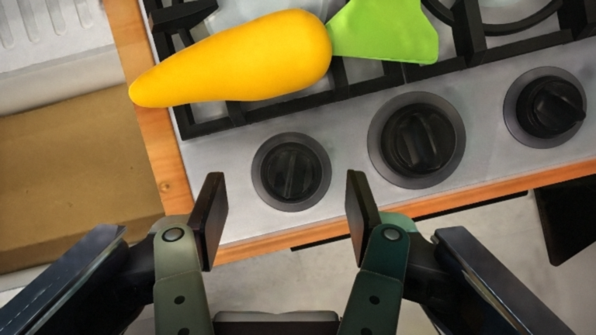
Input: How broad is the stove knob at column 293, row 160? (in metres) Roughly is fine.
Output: Approx. 0.04 m
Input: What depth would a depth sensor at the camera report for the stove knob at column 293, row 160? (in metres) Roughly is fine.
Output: Approx. 0.19 m
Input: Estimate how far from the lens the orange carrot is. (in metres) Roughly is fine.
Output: Approx. 0.16 m
